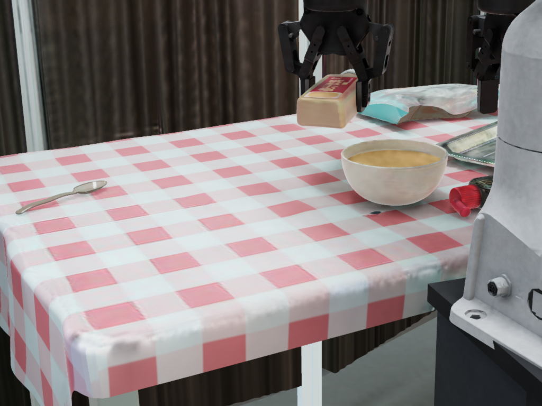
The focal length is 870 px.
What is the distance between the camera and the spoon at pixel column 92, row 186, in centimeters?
104.9
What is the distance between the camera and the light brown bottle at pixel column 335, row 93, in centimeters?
101.1
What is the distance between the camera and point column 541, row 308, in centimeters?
61.9
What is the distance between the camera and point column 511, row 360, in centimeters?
61.3
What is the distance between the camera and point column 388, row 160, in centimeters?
97.9
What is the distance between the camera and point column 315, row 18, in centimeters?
101.9
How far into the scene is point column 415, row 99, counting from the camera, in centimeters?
129.7
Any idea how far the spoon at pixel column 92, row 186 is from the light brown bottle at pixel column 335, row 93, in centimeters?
31.2
